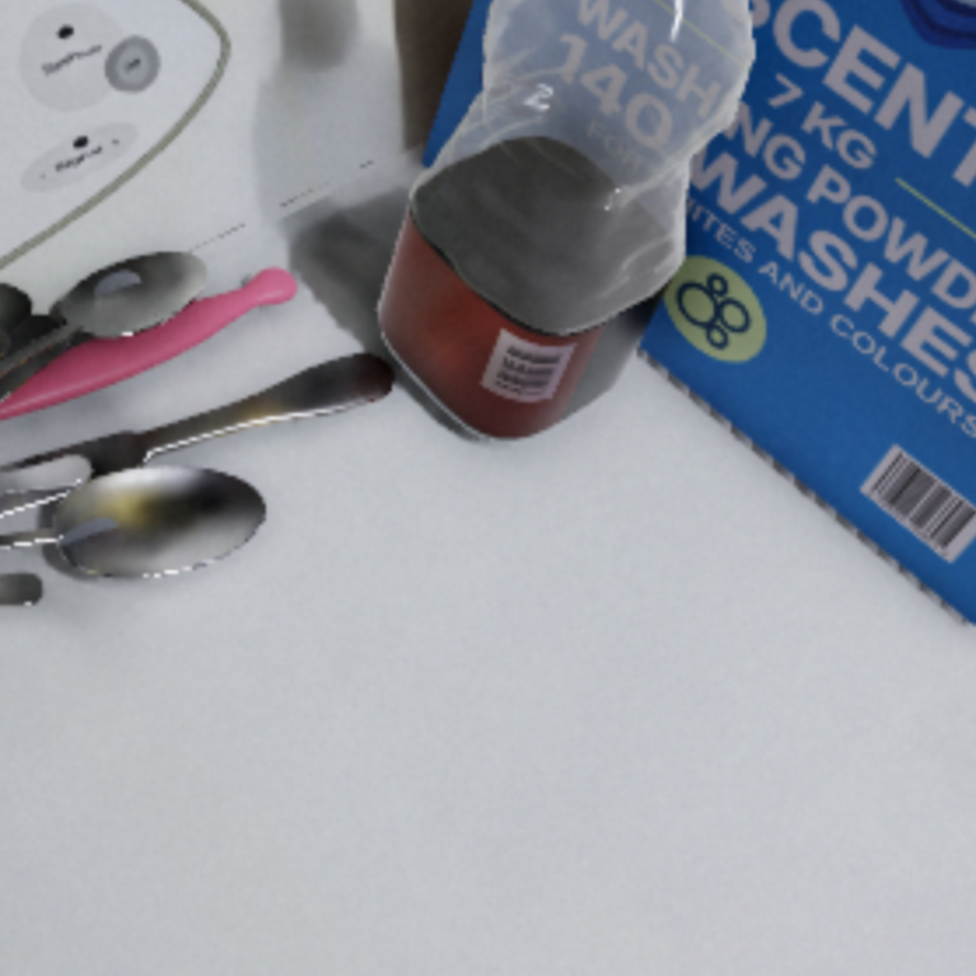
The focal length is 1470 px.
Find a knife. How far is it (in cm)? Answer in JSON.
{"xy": [285, 400], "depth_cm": 51.2}
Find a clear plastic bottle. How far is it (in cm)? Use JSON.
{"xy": [540, 264], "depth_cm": 46.9}
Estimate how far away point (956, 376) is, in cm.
48.8
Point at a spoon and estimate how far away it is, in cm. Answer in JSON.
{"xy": [197, 505], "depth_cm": 47.7}
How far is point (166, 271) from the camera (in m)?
0.529
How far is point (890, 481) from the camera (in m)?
0.529
